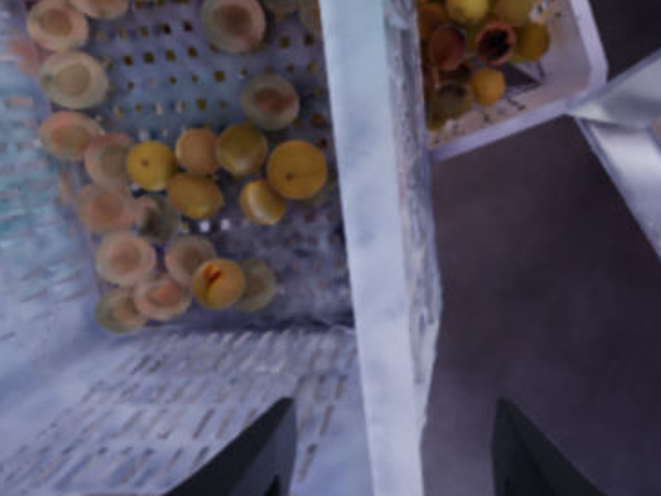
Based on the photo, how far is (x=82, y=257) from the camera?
0.53 metres

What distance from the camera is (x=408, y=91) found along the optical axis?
0.32 meters

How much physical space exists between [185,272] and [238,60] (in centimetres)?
19.0

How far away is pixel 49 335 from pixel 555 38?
0.54m

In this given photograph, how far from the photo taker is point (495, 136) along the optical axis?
0.41 meters

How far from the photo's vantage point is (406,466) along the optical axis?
192 millimetres

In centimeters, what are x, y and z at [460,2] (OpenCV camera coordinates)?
(12.2, -22.5, 44.3)

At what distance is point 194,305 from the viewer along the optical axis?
0.52 m

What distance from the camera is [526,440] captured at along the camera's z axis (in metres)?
0.08

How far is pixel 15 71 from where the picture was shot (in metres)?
0.46

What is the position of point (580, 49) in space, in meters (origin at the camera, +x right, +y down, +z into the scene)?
(0.214, -0.169, 0.398)

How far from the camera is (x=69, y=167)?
508mm

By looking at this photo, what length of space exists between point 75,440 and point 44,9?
331 mm

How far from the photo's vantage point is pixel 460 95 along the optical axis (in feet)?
1.54

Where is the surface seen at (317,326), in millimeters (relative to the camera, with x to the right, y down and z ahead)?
(-5, 69, 475)

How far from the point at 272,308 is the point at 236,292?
6.5 cm
